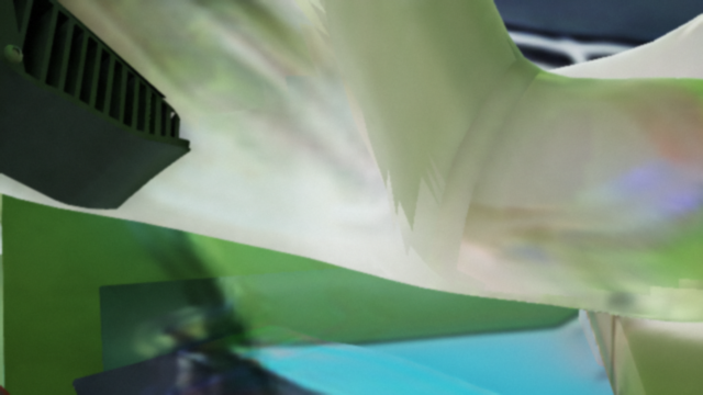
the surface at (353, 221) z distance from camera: 49.5 centimeters.
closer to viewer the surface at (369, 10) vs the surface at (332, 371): The surface at (369, 10).
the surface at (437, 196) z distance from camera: 50.3 centimeters.
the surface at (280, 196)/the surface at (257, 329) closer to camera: The surface at (280, 196).
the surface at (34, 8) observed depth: 49.5 centimeters.
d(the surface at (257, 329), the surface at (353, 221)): 53.0 centimeters.
